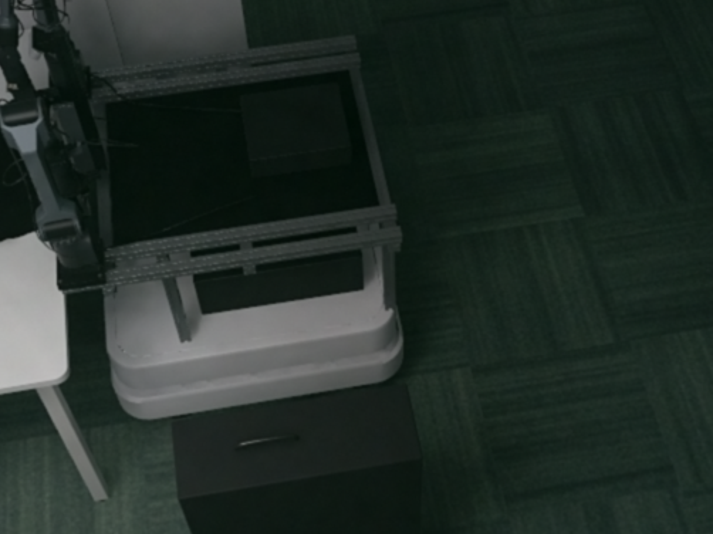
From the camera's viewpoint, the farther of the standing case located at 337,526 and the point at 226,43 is the point at 226,43.
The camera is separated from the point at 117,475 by 3.35 m.
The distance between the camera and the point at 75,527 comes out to 3.25 m.
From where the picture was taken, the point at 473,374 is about 3.50 m away.
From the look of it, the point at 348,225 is 2.88 m from the camera.
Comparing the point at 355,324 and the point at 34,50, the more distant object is the point at 355,324.
